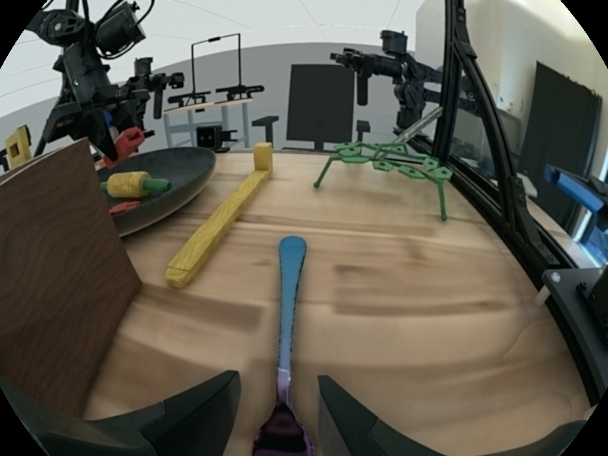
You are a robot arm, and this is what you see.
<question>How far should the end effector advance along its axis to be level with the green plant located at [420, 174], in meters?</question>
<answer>About 0.139 m.</answer>
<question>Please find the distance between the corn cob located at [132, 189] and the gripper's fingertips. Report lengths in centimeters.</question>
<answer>About 27.2 cm.</answer>
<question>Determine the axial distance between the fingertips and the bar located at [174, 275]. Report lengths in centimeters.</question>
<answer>About 6.5 cm.</answer>
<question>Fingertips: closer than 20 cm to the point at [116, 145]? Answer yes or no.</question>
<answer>No.</answer>
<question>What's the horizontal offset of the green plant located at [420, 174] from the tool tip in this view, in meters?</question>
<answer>Right by 0.128 m.</answer>
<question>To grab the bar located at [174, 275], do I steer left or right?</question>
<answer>Left.</answer>
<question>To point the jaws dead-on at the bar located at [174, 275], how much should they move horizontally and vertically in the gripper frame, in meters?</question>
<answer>Left by 0.076 m, up by 0.030 m.</answer>
